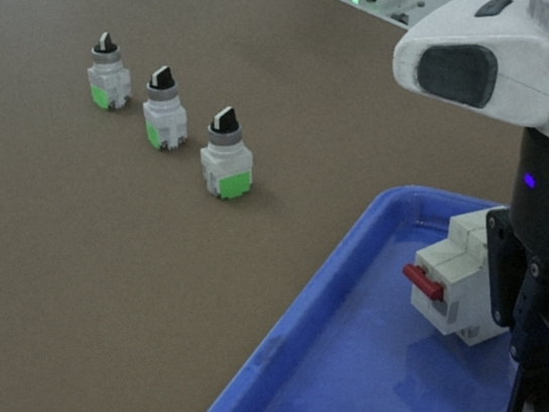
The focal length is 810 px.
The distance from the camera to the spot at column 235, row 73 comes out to 89 cm.
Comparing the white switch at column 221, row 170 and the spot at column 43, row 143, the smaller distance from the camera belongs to the white switch at column 221, row 170.
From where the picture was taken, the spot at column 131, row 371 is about 50 cm away.
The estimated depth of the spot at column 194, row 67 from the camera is 91 cm.
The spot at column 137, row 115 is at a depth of 81 cm.
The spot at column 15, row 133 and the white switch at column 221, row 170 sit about 25 cm from each other.
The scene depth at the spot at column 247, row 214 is 65 cm.
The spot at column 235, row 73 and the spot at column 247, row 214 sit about 29 cm from each other.
